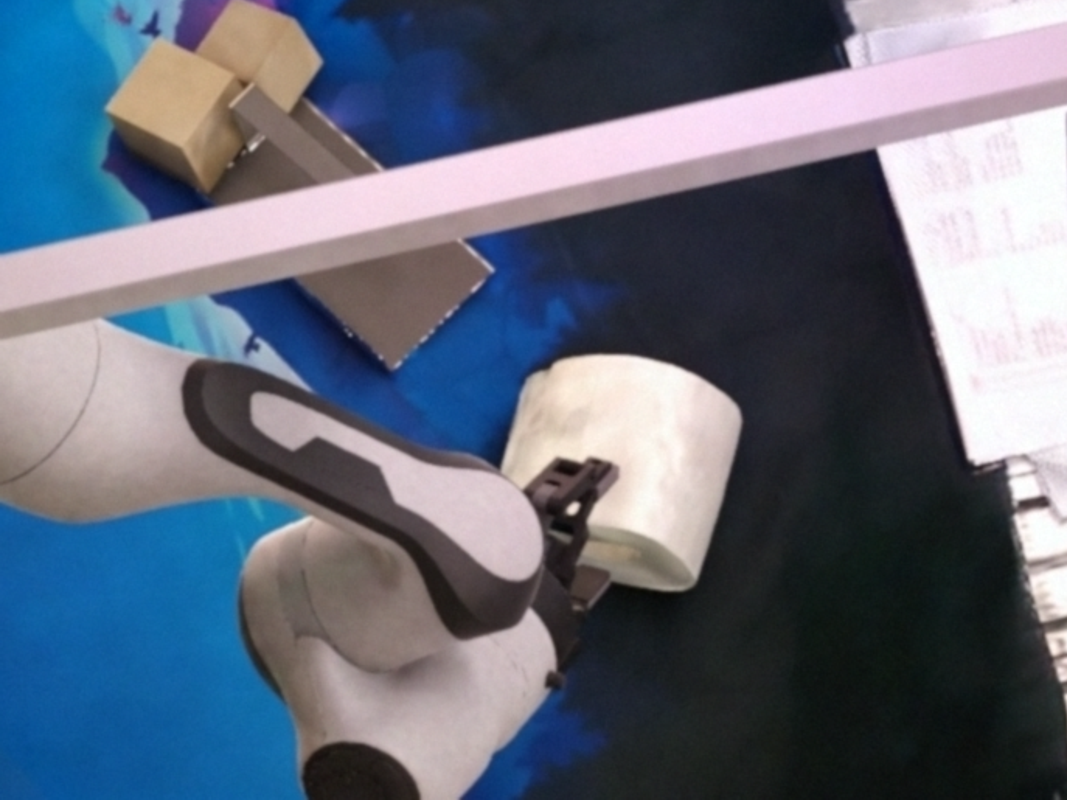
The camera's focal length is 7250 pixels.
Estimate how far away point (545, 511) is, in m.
4.18
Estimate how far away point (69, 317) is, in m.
3.32
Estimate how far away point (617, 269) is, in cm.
446.4
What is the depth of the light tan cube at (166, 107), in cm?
457.9
